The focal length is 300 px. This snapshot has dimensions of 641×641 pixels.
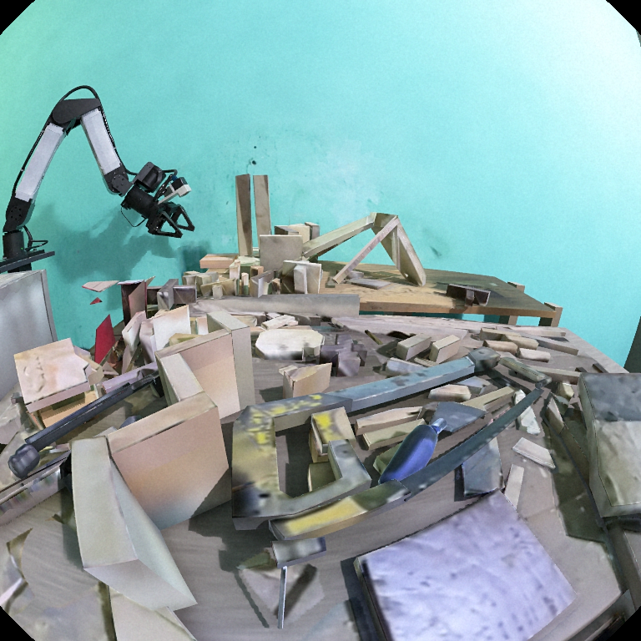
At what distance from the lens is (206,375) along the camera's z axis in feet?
0.838

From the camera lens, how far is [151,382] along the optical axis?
0.925 ft

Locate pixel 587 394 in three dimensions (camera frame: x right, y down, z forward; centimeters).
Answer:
(33.4, 9.2, 25.5)

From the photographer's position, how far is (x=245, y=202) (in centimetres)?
64.0

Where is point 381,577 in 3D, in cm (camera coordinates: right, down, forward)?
(3.9, 16.4, 13.5)

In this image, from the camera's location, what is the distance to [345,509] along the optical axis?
0.505ft

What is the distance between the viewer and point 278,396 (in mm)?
327

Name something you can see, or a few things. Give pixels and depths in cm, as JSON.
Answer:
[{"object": "loose offcut", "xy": [398, 433], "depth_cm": 27.2}, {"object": "pale lavender square block", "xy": [457, 585], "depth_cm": 12.2}, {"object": "blue handled scraper", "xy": [461, 414], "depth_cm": 28.4}, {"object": "loose board", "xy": [246, 304], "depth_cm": 49.8}]

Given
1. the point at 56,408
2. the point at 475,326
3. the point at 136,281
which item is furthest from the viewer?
the point at 475,326

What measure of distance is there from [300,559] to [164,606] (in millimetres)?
93

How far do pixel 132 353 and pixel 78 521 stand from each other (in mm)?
305

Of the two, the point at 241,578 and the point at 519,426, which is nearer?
the point at 241,578

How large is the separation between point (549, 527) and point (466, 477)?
0.101m

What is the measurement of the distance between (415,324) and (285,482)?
15.36 inches

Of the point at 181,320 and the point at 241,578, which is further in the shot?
the point at 181,320

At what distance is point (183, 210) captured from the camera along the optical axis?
710 mm

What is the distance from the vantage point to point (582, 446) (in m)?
0.222

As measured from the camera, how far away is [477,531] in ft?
0.529
